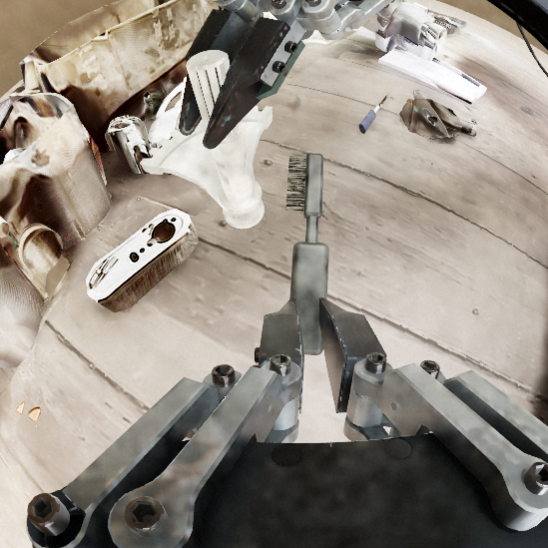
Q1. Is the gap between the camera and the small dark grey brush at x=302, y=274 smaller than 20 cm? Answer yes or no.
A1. yes

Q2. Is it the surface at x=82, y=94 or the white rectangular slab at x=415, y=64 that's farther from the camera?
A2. the white rectangular slab at x=415, y=64

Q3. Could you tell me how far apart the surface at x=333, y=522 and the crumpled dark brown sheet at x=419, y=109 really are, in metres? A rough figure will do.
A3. 0.52 m

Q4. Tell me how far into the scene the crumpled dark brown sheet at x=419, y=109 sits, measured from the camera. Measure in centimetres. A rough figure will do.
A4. 39 cm

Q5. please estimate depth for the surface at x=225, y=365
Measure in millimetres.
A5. 62 mm

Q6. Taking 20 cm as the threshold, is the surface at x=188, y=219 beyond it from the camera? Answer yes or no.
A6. yes

